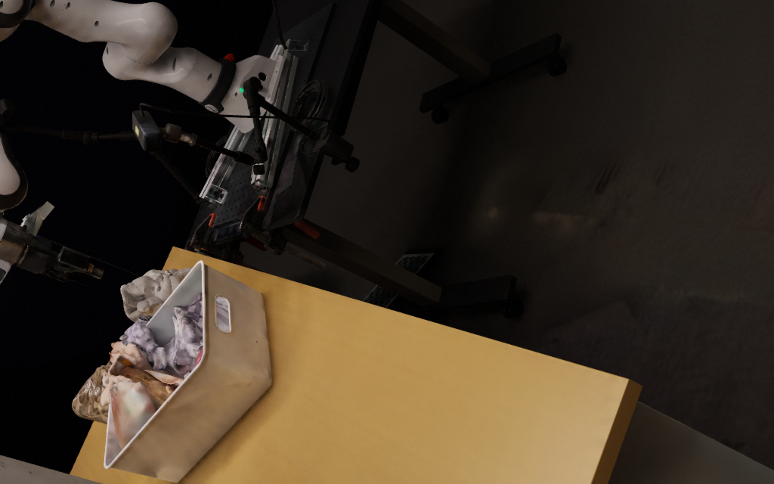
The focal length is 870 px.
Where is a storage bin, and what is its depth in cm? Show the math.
Location: (188, 426)
Opposite edges: (143, 475), (246, 284)
Apparent span = √((246 − 143)² + (475 − 284)²) = 217 px
True span ≈ 44.1 cm
Depth = focal length × true span ÷ apparent span = 870 × 44.1 ÷ 217 = 176.8 cm
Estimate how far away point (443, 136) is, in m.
3.025
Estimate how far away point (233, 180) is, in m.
2.277
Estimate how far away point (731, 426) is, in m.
1.731
